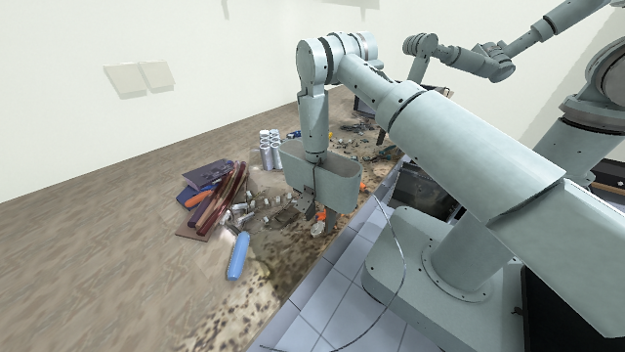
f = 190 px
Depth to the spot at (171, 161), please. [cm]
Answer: 69.6
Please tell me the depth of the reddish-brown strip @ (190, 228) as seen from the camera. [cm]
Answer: 45.3
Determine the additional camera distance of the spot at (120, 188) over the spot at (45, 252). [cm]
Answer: 16.8
